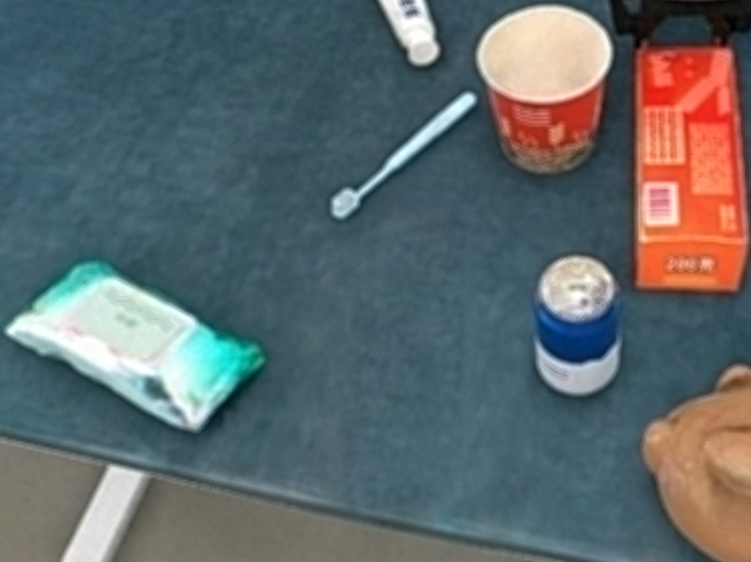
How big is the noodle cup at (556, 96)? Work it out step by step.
Physical span: about 14.7 cm
Edges: (530, 8), (577, 165)
Span in the image = sqrt((577 - 530)^2 + (165 - 8)^2) = 164 px
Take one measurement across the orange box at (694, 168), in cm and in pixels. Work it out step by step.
Physical span: about 8.9 cm
Edges: (636, 168), (742, 168)
Span in the image = 742 - 636 = 106 px
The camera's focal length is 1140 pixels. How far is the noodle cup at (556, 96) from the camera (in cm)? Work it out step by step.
Depth = focal length * physical span / span in the image = 1140 * 14.7 / 164 = 102.2 cm
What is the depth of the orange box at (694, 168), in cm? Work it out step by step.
Depth = focal length * physical span / span in the image = 1140 * 8.9 / 106 = 95.7 cm
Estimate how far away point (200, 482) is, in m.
0.910
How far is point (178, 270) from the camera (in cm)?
101.5
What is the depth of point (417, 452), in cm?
89.5
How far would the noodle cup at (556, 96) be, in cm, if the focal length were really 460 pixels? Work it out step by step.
Depth = focal length * physical span / span in the image = 460 * 14.7 / 164 = 41.2 cm
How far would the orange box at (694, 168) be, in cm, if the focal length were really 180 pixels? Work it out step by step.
Depth = focal length * physical span / span in the image = 180 * 8.9 / 106 = 15.1 cm
